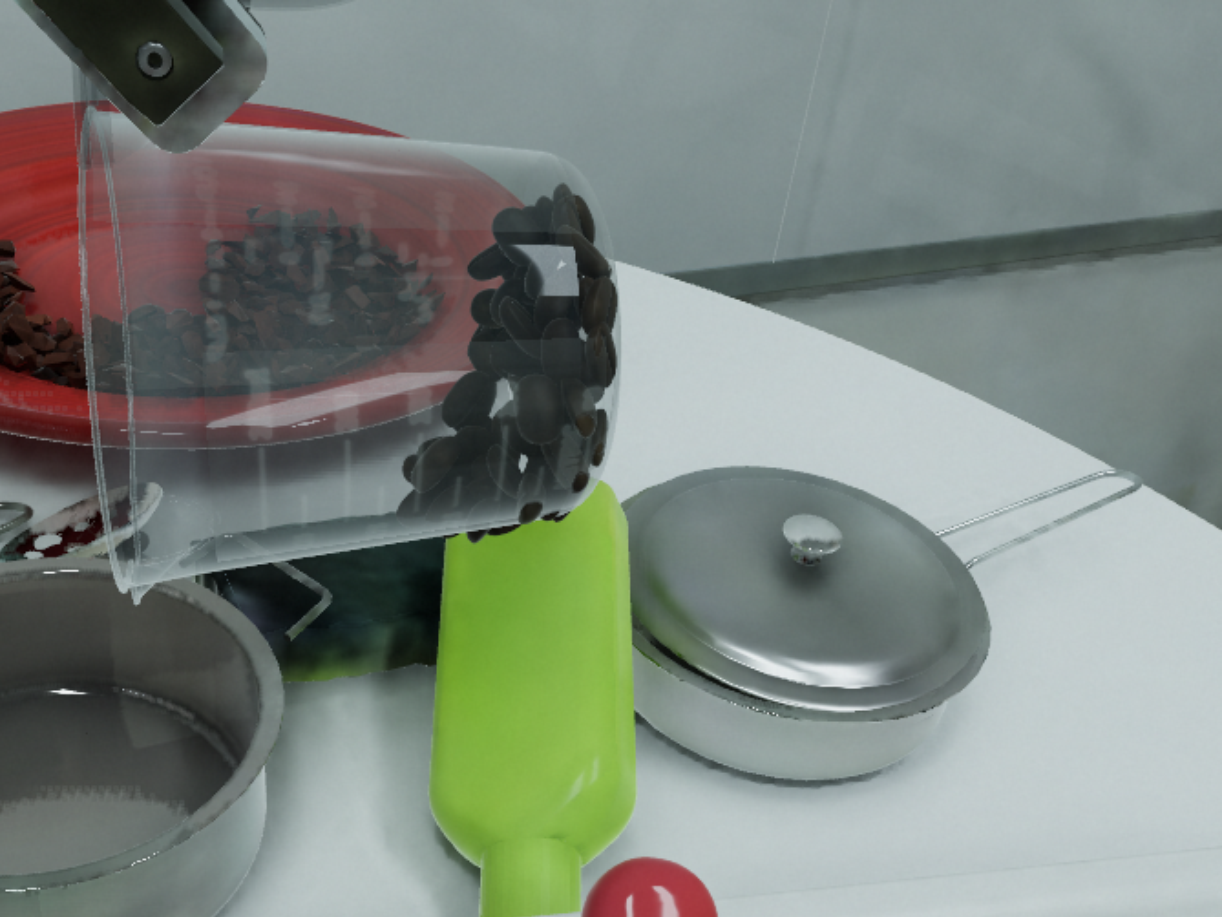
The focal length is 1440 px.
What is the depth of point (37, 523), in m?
0.39
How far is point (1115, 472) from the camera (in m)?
0.41
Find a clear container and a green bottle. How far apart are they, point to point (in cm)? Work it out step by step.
Clear container: pixel (448, 362), depth: about 22.3 cm
Green bottle: pixel (523, 706), depth: about 30.5 cm
Gap across the image: about 6.4 cm
Depth gap = 30.5 - 22.3 = 8.2 cm
Total distance = sqrt(gap across the image^2 + depth gap^2) = sqrt(6.4^2 + 8.2^2) = 10.4 cm
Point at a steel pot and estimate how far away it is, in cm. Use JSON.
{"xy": [99, 753], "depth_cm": 32.6}
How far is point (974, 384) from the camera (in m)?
1.15
